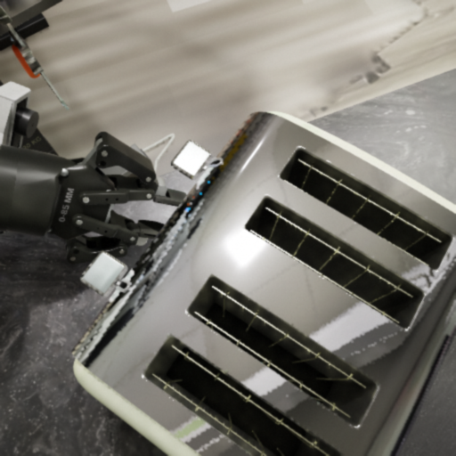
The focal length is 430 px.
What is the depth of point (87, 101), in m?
1.512
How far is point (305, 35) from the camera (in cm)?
162.3
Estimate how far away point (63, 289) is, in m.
0.469
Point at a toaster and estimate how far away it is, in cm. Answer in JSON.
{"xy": [292, 240], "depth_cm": 36.5}
